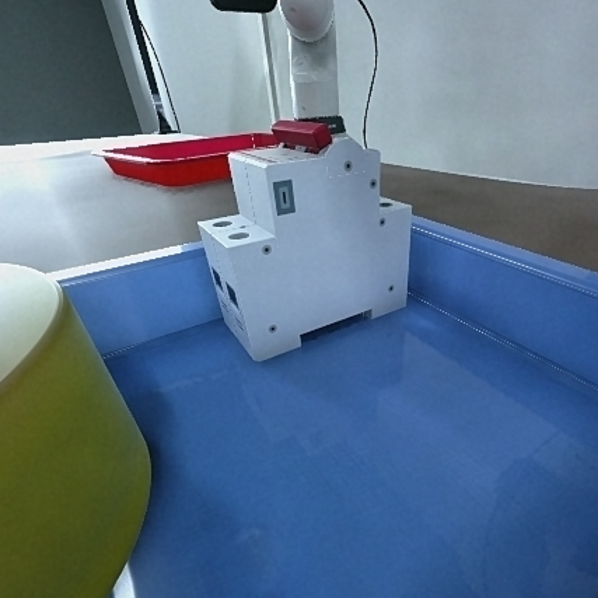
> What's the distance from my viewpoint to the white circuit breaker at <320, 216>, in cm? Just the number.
13.5
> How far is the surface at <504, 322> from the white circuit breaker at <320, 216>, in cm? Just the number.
8.2
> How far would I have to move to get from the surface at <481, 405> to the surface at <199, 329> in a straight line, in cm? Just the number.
12.1
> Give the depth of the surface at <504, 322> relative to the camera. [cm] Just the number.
13.6
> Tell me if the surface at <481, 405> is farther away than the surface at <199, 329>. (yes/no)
no
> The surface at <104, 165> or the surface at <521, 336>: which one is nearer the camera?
surface at <521, 336>
